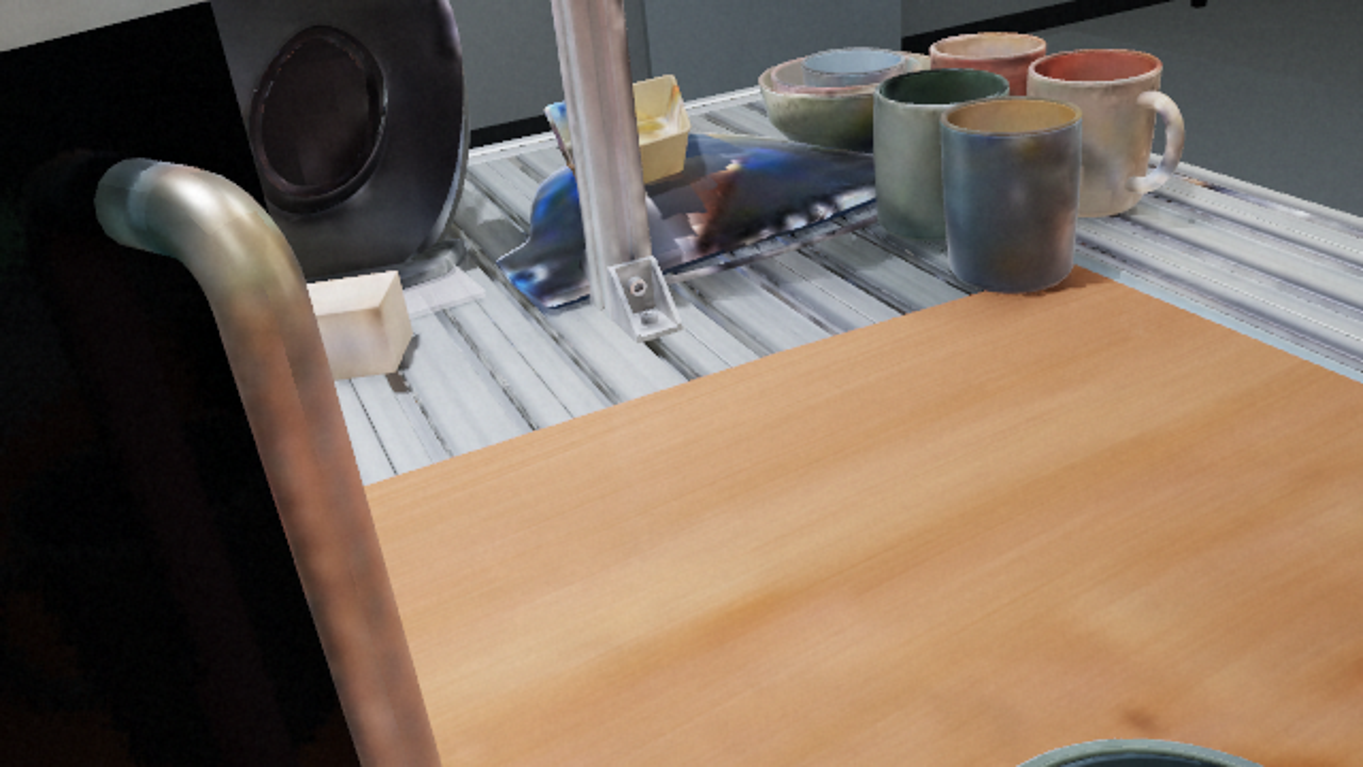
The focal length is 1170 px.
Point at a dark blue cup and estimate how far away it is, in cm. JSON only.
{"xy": [1019, 243], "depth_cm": 63.1}
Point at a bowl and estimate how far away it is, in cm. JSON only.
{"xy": [850, 124], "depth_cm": 82.4}
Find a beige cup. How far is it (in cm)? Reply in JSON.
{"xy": [1114, 86], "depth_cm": 69.3}
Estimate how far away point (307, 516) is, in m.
0.183
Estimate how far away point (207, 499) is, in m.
0.202
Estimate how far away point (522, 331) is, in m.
0.672
